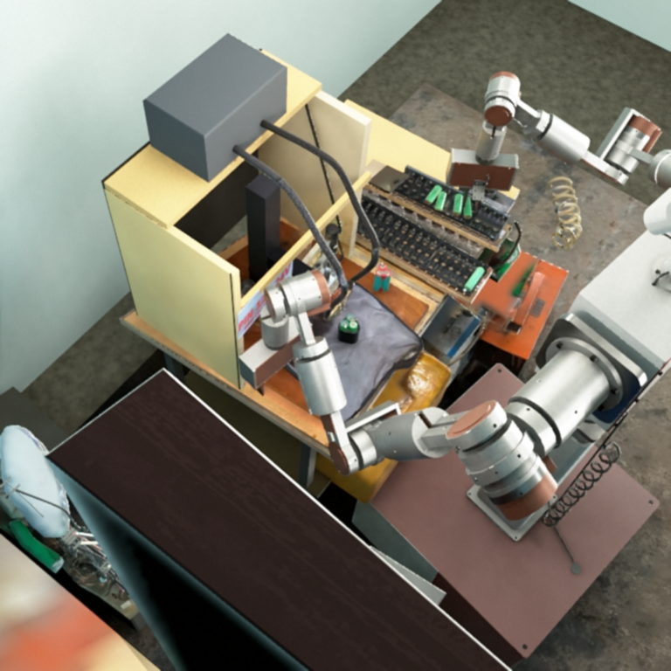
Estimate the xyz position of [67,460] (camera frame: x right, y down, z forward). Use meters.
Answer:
(-0.264, 0.123, 0.825)

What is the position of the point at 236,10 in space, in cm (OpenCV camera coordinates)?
(-28.9, -94.4, 243.8)

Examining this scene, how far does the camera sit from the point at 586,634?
92.72 inches

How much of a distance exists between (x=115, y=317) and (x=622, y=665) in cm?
186.3

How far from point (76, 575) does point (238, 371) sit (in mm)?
787

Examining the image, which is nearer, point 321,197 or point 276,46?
point 321,197

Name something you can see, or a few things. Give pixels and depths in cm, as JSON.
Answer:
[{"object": "black cell rack", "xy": [452, 269], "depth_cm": 200.7}]

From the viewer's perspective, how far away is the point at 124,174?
5.081 ft

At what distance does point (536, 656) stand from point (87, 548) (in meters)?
1.456

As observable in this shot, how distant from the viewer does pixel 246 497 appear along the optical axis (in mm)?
819

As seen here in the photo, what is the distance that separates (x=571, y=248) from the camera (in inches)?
119.83

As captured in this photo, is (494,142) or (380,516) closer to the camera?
(494,142)

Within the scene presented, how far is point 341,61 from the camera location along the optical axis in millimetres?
3201

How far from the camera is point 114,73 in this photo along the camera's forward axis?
2142mm

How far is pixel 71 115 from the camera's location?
6.876 ft

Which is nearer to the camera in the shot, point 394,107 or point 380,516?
point 380,516

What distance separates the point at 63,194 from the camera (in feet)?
7.363

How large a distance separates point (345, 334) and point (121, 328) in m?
1.154
